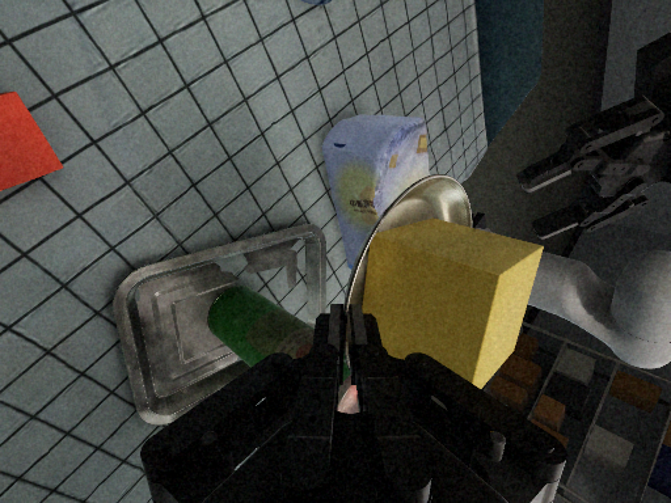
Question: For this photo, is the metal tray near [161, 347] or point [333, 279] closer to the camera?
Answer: the metal tray near [161, 347]

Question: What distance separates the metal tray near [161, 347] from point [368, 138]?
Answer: 31.4 cm

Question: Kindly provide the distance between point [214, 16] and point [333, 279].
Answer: 34.6 cm

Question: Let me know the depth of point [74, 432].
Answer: 34.5 cm

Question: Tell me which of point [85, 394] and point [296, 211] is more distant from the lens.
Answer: point [296, 211]

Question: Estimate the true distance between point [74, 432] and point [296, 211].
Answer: 31.6 cm

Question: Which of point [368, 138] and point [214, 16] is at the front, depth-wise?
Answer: point [214, 16]

